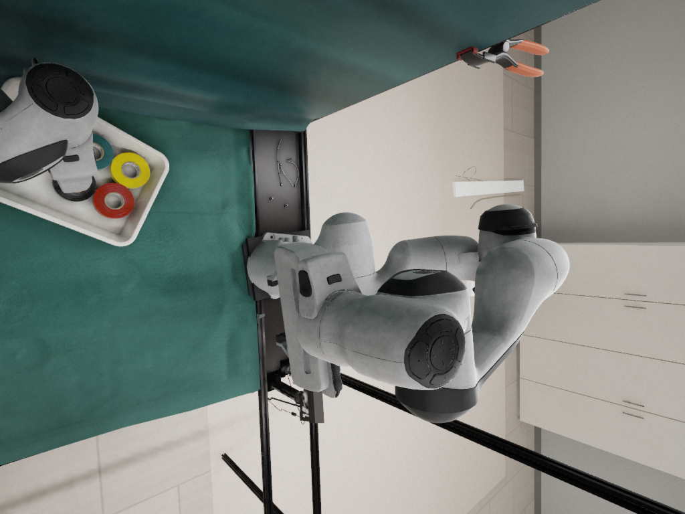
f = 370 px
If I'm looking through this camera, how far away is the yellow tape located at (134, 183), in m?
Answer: 0.801m
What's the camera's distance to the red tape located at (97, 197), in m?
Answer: 0.758m
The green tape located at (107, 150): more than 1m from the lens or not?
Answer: Nope
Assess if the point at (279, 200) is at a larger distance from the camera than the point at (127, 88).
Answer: Yep
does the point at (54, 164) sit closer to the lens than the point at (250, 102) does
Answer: Yep
